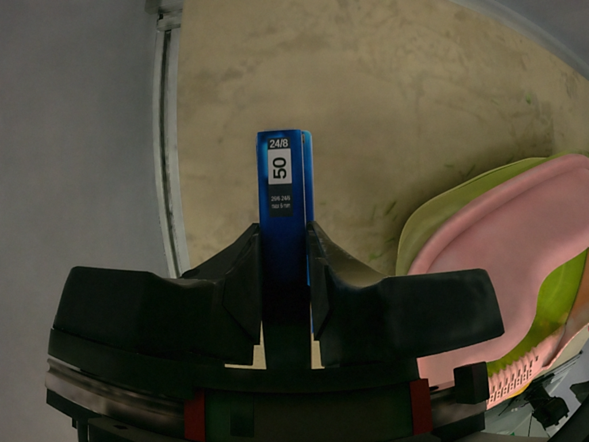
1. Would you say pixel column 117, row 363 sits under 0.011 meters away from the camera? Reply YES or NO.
NO.
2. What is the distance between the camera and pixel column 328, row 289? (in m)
Relative to the camera, pixel column 328, row 289 sits at a depth of 0.077 meters.
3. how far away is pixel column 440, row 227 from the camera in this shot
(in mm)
Pixel column 440, row 227 appears at a camera distance of 155 millimeters.
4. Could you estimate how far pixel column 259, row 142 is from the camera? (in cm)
In this image, the depth of pixel column 259, row 142 is roughly 12.9 centimeters.
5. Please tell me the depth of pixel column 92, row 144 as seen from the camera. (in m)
Pixel column 92, row 144 is at a depth of 0.163 meters.
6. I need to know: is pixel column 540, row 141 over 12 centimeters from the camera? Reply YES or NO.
YES.
